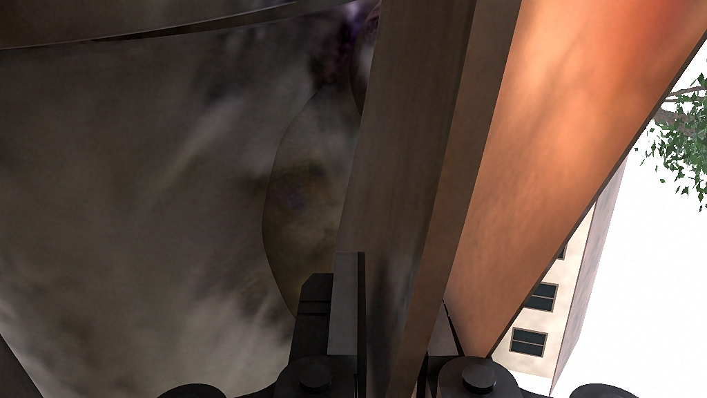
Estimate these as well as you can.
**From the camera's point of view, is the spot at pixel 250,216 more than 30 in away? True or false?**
False.

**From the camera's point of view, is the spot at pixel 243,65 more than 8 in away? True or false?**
True.

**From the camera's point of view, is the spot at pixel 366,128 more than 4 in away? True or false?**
True.

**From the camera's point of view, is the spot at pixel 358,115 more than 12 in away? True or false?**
True.

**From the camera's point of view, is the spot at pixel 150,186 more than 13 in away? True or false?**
True.

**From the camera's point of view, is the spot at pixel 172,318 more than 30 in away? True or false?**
False.

